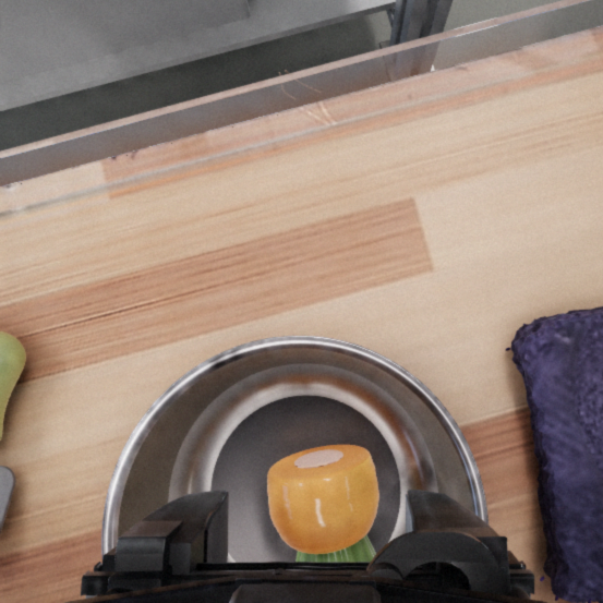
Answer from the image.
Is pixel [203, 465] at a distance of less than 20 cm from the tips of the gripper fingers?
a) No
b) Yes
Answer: b
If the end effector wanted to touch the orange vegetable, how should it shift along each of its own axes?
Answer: Right: 0.1 cm, then up: 0.9 cm, then forward: 1.0 cm.
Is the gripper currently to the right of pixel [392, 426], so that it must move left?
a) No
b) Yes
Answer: a
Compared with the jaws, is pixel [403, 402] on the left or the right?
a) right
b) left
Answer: a
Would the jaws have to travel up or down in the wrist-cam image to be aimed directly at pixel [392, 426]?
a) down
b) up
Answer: b
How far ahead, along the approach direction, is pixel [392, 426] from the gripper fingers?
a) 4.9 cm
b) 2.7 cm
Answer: a
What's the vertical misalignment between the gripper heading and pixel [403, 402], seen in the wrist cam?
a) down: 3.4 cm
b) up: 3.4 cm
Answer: b
